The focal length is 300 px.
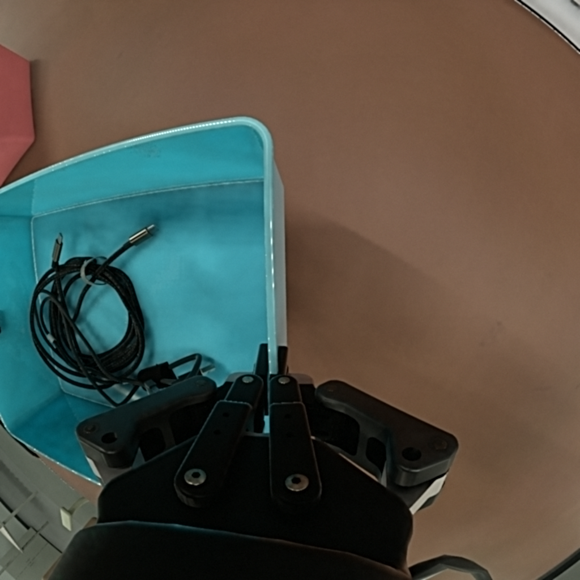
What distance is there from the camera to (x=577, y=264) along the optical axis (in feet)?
0.760

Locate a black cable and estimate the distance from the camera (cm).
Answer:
(156, 374), 23.8 cm

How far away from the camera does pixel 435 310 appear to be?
10.77 inches

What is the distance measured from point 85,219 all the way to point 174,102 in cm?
15.8

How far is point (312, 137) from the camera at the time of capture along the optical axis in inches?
10.15

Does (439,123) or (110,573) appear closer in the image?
(110,573)

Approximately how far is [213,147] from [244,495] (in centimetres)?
14.1

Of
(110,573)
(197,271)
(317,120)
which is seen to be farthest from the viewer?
(317,120)

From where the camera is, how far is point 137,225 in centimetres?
22.6

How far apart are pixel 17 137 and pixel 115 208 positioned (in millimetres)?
294

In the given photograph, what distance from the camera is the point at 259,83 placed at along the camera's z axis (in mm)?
252

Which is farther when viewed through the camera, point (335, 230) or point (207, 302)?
point (335, 230)

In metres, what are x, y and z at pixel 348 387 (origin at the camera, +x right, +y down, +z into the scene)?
(0.023, 0.038, 0.111)

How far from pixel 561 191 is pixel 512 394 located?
241mm

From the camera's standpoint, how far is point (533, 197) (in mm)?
229

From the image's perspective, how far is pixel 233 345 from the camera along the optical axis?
234 mm

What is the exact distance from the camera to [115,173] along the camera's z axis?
15.5 centimetres

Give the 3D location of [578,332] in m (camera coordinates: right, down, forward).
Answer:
(0.354, 0.052, 0.245)
